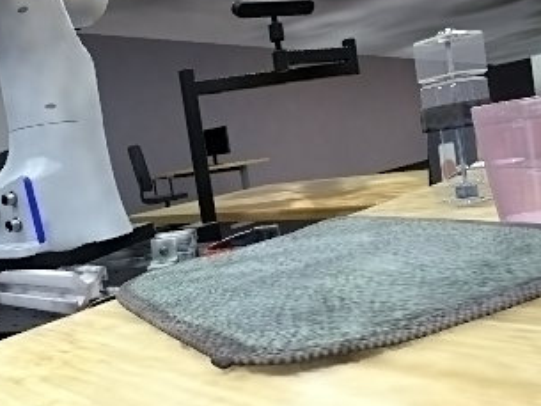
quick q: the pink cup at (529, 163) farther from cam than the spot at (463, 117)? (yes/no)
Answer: no
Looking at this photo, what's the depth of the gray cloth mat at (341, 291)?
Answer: approximately 251 millimeters
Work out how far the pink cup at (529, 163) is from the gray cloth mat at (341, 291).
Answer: approximately 164 millimeters
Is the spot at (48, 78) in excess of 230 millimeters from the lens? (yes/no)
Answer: yes
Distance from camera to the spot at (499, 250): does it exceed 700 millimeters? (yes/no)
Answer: no
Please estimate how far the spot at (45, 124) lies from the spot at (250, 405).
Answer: approximately 495 millimeters
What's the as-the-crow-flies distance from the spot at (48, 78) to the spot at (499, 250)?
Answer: approximately 487 millimeters
